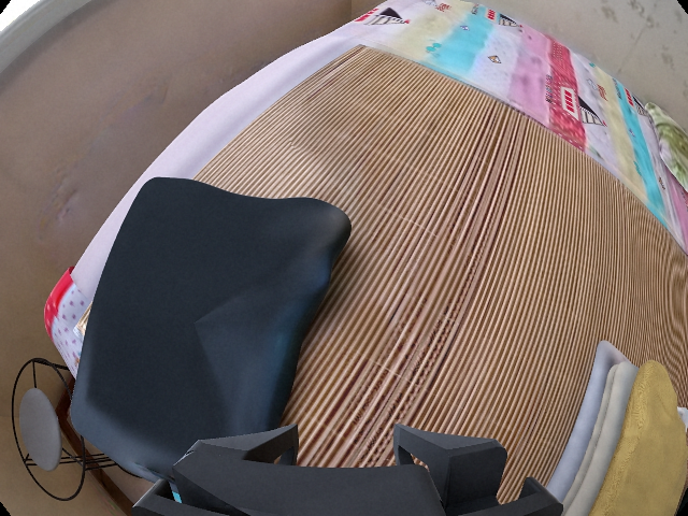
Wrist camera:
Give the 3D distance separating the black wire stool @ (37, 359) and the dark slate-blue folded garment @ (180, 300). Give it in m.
Approximately 0.627 m.
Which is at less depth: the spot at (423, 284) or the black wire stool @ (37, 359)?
The spot at (423, 284) is the nearer one.
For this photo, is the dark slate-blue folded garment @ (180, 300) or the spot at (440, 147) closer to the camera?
Should be the dark slate-blue folded garment @ (180, 300).
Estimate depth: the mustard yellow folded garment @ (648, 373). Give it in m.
0.172 m from the camera.
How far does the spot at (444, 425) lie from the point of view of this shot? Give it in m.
It's about 0.246 m away.
